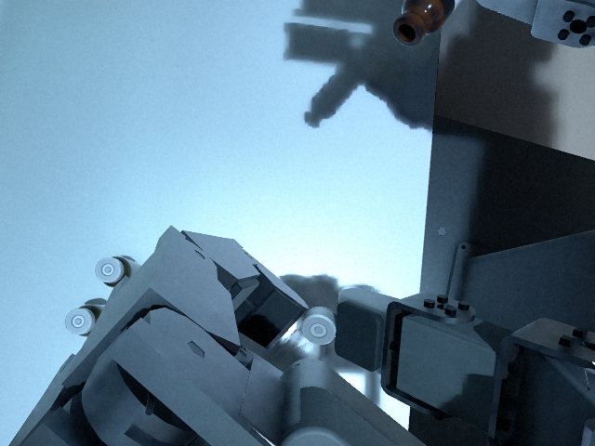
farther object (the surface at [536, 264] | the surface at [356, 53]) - The surface at [536, 264].
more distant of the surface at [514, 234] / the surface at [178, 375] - The surface at [514, 234].
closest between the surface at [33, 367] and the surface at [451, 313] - The surface at [451, 313].
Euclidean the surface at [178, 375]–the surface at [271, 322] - 12.2 centimetres.
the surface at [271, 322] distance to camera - 19.6 centimetres.
